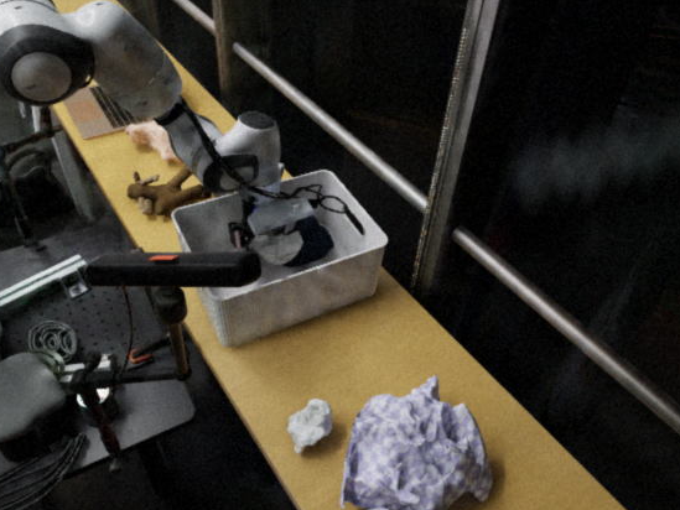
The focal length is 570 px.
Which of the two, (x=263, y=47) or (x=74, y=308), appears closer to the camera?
(x=74, y=308)

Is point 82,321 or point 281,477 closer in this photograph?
point 281,477

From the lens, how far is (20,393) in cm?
94.3

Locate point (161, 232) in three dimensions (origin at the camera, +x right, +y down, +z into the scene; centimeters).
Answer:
(-43.9, -5.6, 140.4)

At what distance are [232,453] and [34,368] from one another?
0.94 m

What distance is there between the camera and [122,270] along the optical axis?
21.50 inches

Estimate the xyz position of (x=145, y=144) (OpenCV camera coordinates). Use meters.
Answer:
(-0.558, -0.318, 1.631)

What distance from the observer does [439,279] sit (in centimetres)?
129.4

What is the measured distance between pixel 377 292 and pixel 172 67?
660 millimetres

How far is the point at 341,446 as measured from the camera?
1.03 metres

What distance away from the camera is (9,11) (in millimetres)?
717

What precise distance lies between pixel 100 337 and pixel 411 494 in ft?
2.21

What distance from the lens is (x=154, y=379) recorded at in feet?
2.59

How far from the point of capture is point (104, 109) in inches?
69.76

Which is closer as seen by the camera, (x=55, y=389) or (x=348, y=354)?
(x=55, y=389)

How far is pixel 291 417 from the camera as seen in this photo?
102.4cm

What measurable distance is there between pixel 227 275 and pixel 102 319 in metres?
0.76
